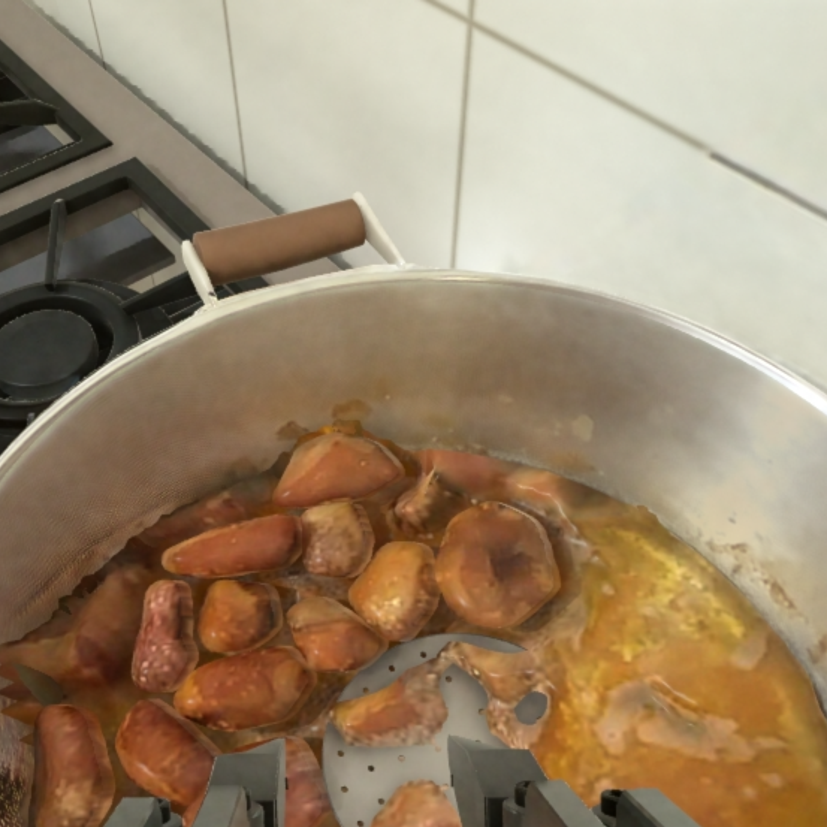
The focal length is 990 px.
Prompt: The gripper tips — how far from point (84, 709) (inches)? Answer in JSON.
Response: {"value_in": 9}

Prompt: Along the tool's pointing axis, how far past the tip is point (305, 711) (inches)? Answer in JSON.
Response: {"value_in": 8}

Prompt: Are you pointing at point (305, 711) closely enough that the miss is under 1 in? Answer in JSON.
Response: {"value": false}

